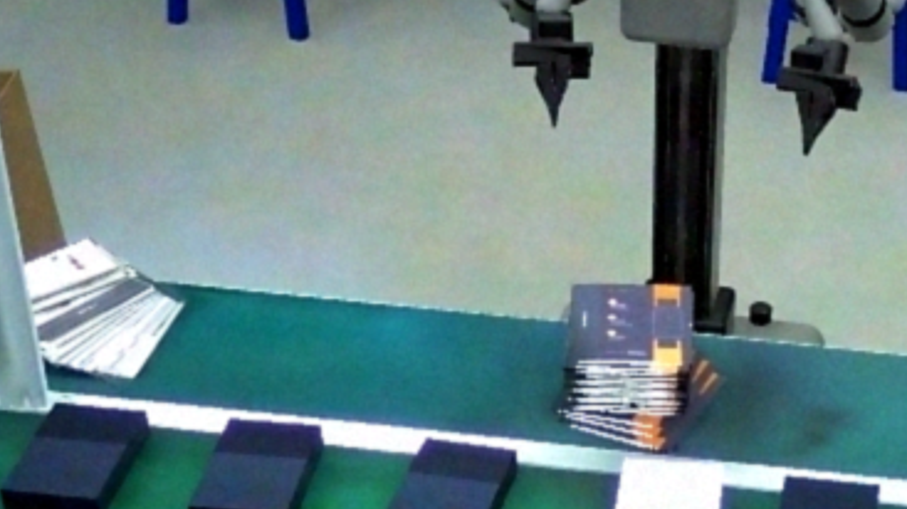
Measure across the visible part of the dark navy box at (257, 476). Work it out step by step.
Physical size ≈ 11.6 cm
Opposite edges: (203, 472), (310, 481)
Size in pixels = √((310 - 203)² + (481 - 472)²) = 107 px
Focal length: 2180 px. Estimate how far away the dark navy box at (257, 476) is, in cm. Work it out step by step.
Distance from the camera = focal length · physical size / size in pixels = 2180 · 11.6 / 107 = 236.3 cm
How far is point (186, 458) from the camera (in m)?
2.470
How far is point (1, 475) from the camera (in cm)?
243.0
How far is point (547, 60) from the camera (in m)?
2.791
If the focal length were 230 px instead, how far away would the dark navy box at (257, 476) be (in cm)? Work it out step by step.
Distance from the camera = focal length · physical size / size in pixels = 230 · 11.6 / 107 = 24.9 cm
